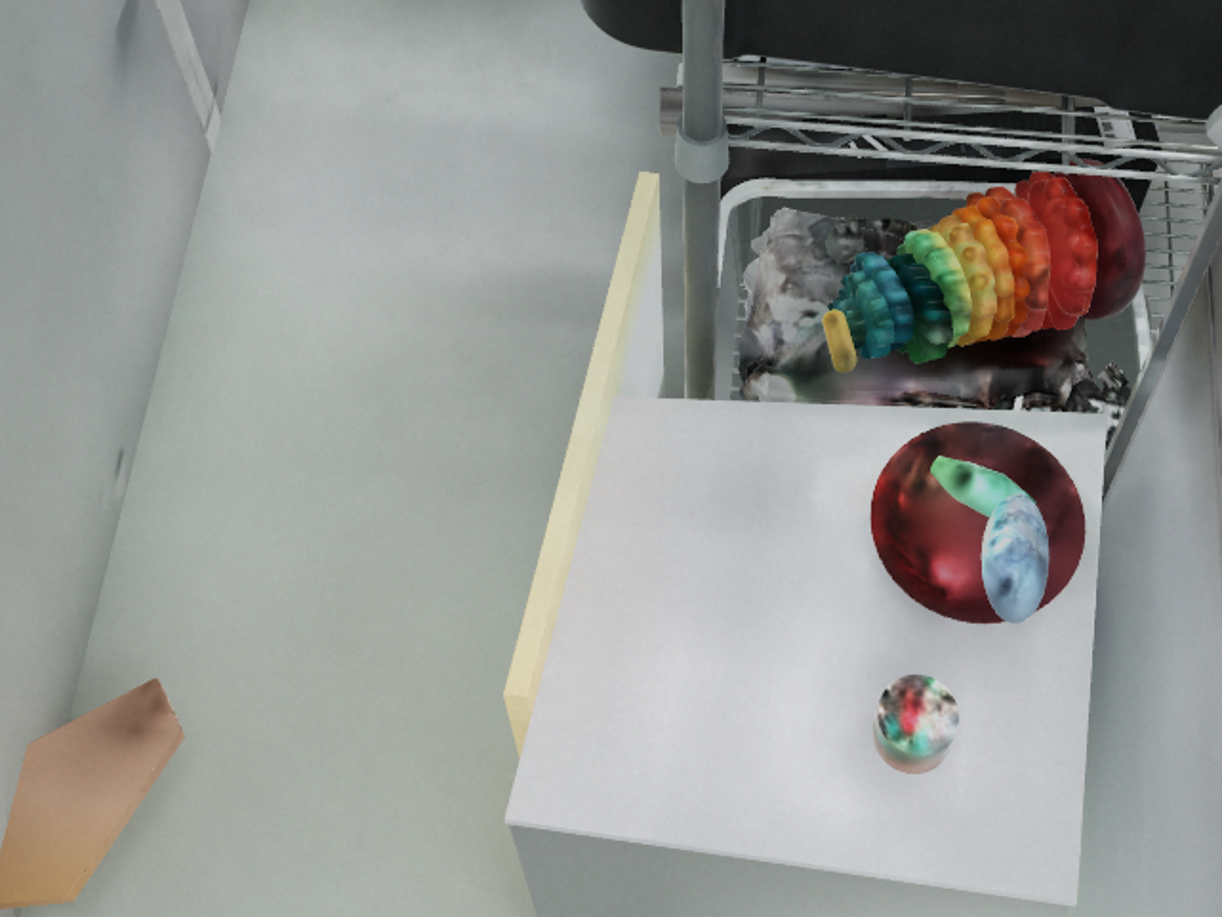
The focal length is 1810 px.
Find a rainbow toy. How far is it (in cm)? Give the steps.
Location: (933, 286)
Edges: (831, 301), (1143, 229)
Size in the image = √((1143 − 831)² + (301 − 229)²) = 320 px
Actual size ≈ 28.9 cm
Distance = focal length × actual size ÷ size in the image = 1810 × 28.9 ÷ 320 = 163.5 cm
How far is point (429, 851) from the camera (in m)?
1.649
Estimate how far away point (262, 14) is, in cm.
215.4
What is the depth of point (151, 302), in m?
1.859
